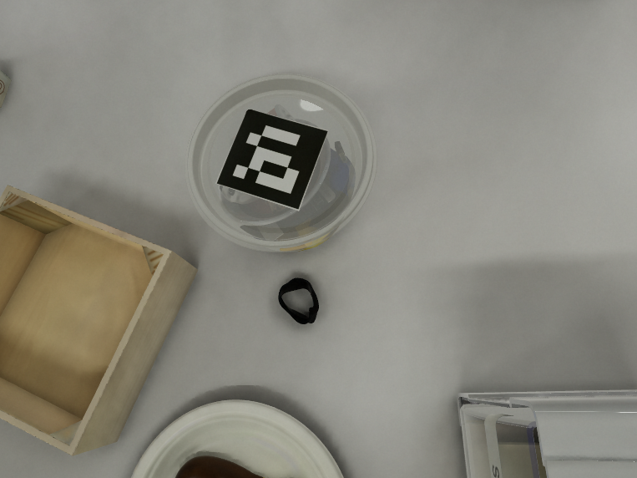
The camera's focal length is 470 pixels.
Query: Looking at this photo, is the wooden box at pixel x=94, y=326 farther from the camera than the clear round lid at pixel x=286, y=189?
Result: yes
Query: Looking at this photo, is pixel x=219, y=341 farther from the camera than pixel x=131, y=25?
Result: no
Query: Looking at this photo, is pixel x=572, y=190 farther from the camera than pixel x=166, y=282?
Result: yes
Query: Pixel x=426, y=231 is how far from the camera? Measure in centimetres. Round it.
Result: 36cm
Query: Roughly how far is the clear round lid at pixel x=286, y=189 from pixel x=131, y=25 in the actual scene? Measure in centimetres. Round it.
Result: 26cm
